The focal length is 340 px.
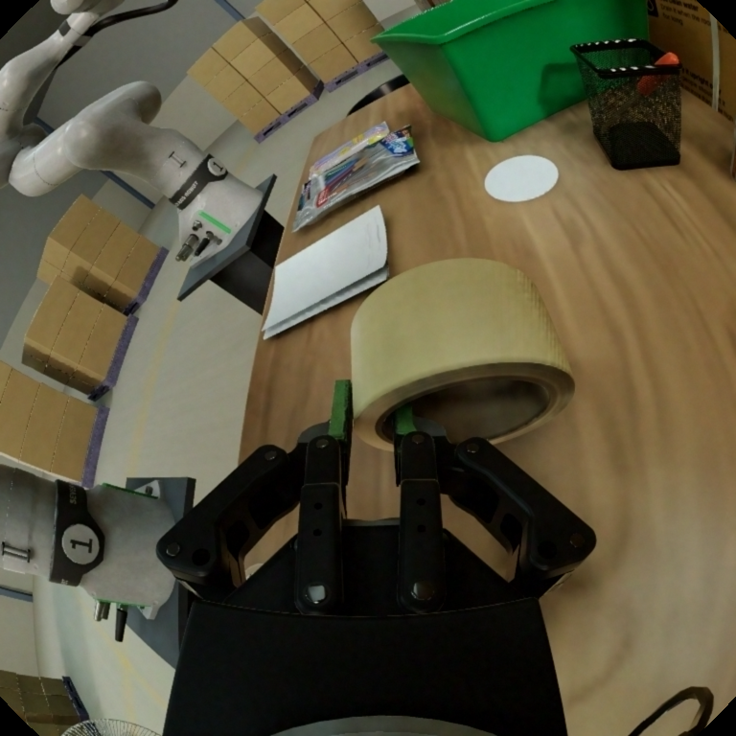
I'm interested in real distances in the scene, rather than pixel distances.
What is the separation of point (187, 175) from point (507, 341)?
609 mm

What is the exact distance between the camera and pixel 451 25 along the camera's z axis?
0.976 feet

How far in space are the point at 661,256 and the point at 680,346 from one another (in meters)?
0.07

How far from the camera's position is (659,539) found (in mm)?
112

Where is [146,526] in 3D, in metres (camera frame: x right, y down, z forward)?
(-0.244, 0.174, 0.290)

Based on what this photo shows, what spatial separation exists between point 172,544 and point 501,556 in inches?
6.38

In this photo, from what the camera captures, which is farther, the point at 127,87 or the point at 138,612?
the point at 127,87

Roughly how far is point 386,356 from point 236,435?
159.0 centimetres

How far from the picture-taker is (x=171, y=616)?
0.26 m

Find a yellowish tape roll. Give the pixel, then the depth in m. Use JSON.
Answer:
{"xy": [490, 353], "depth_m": 0.104}

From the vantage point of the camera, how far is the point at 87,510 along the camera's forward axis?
242 mm

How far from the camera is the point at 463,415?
18.6cm

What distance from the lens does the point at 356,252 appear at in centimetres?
33.3

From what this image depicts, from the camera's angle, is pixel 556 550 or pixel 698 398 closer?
pixel 556 550

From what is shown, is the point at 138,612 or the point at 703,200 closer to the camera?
the point at 703,200

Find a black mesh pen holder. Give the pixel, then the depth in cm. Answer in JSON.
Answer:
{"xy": [637, 160], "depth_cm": 19.1}

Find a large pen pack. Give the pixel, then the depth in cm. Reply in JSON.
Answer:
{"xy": [382, 152], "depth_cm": 37.4}

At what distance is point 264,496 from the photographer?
12.5cm

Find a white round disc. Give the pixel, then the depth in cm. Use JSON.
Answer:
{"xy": [505, 180], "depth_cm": 26.7}

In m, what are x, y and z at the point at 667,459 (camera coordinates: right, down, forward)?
(0.159, 0.049, 0.126)

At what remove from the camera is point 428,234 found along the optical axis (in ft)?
0.97
